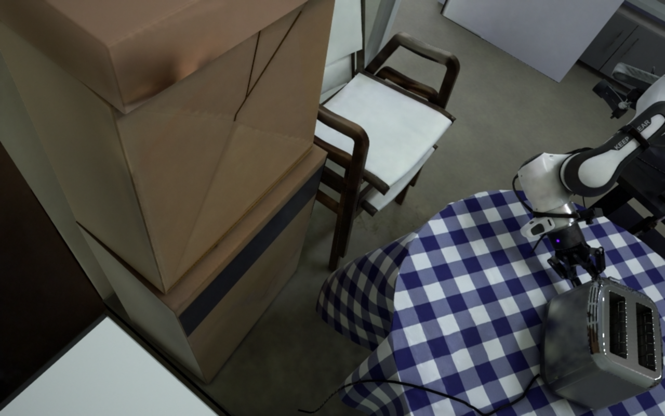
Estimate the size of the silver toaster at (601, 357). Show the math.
True size ~ 27.8 cm
Edges: (601, 277), (601, 409)
Apparent size = 409 - 277 = 132 px
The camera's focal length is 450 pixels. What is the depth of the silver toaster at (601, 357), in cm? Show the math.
Depth = focal length * true size / apparent size = 450 * 27.8 / 132 = 94.8 cm
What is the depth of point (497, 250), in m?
1.164
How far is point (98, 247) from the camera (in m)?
0.997
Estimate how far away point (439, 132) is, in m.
1.586
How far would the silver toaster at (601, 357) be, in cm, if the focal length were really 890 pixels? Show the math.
Depth = focal length * true size / apparent size = 890 * 27.8 / 132 = 187.4 cm
